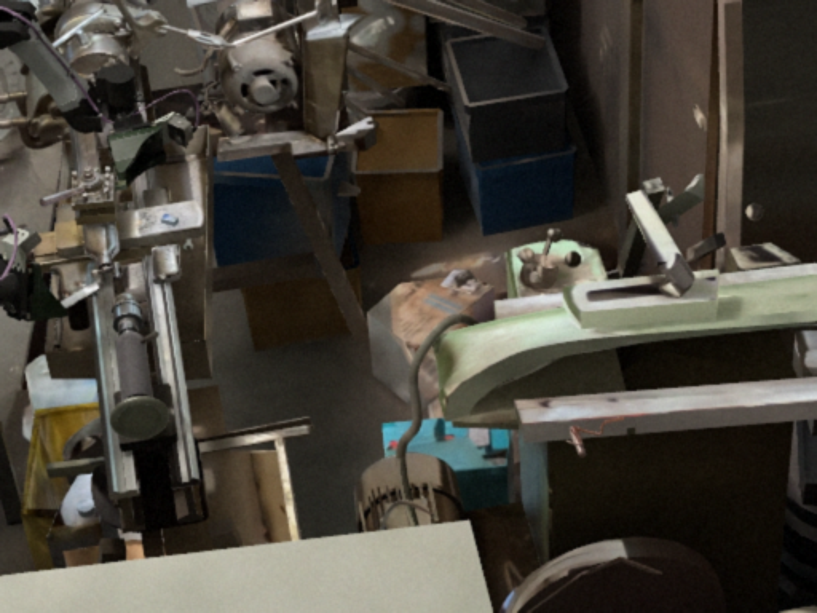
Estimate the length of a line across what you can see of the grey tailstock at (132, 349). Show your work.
Physical size ≈ 28.0 cm
Edge pixels: (124, 292), (146, 447)
Size in the image = √((146 − 124)² + (447 − 292)²) = 157 px
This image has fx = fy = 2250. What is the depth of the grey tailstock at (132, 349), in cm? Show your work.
Distance from the camera = focal length × physical size ÷ size in the image = 2250 × 28.0 ÷ 157 = 401.3 cm
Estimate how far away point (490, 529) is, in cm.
443.4
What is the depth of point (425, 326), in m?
5.27
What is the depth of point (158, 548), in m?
3.93
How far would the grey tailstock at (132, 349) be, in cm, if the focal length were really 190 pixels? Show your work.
Distance from the camera = focal length × physical size ÷ size in the image = 190 × 28.0 ÷ 157 = 33.9 cm
